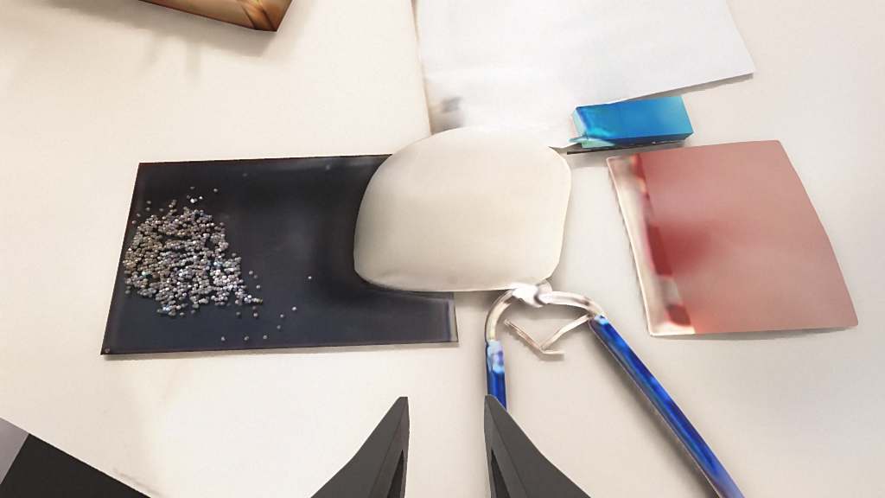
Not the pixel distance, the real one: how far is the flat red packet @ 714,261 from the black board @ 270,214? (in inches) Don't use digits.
nine inches
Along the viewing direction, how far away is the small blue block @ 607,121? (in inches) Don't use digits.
seven inches
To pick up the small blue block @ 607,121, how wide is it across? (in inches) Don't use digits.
one inch
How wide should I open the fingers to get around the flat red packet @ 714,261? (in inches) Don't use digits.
four inches
